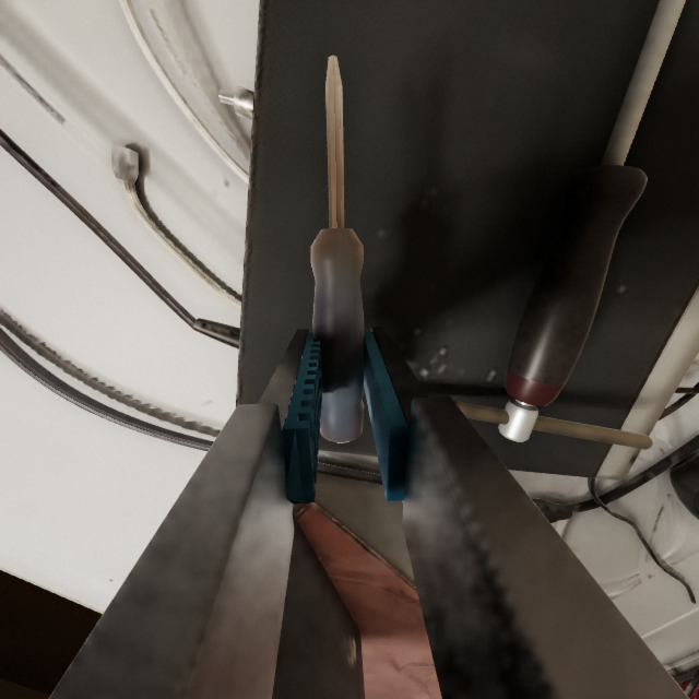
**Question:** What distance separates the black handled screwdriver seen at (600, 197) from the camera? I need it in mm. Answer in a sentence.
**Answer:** I'd estimate 87mm.

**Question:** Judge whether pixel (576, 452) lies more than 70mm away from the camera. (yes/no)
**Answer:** Yes.

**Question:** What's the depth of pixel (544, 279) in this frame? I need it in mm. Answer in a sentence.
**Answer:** That's 101mm.

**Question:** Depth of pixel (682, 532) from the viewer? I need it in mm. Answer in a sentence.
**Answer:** Pixel (682, 532) sits about 246mm away.

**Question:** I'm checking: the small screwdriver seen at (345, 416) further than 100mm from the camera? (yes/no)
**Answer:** No.

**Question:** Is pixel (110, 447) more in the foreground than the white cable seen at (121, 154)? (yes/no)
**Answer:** No.

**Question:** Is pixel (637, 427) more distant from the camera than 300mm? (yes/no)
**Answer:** No.

